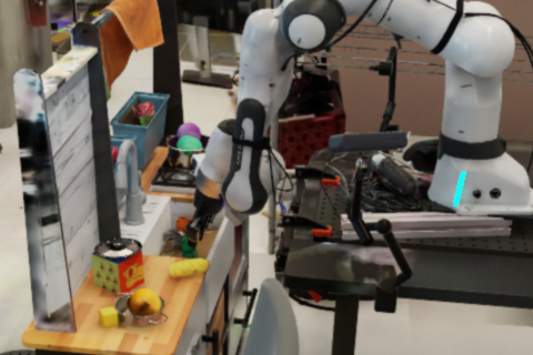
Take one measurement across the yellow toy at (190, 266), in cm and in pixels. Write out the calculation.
Actual size: about 9.0 cm
Opposite edges: (167, 270), (207, 264)
Size in pixels = sqrt((207 - 167)^2 + (270 - 264)^2) = 40 px
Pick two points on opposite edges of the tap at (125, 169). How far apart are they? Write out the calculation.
Actual size: about 10.7 cm
Opposite edges: (124, 140), (127, 188)
Size in pixels = sqrt((127 - 124)^2 + (188 - 140)^2) = 48 px
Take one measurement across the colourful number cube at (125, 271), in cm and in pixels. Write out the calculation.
Actual size: about 10.3 cm
Opposite edges: (93, 273), (143, 271)
Size in pixels = sqrt((143 - 93)^2 + (273 - 271)^2) = 50 px
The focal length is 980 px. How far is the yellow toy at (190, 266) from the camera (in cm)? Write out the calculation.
Distance from the camera = focal length * actual size / size in pixels = 980 * 9.0 / 40 = 220.5 cm
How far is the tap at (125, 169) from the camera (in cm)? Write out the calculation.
Distance from the camera = focal length * actual size / size in pixels = 980 * 10.7 / 48 = 218.5 cm
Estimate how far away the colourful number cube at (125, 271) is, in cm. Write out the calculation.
Distance from the camera = focal length * actual size / size in pixels = 980 * 10.3 / 50 = 201.9 cm
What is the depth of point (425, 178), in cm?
212.4
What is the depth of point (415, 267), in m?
1.861
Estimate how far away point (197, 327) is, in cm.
212.9
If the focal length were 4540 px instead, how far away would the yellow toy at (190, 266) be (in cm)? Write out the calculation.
Distance from the camera = focal length * actual size / size in pixels = 4540 * 9.0 / 40 = 1021.5 cm
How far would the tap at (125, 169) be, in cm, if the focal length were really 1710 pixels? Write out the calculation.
Distance from the camera = focal length * actual size / size in pixels = 1710 * 10.7 / 48 = 381.2 cm
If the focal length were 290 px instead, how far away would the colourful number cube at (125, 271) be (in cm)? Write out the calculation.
Distance from the camera = focal length * actual size / size in pixels = 290 * 10.3 / 50 = 59.7 cm
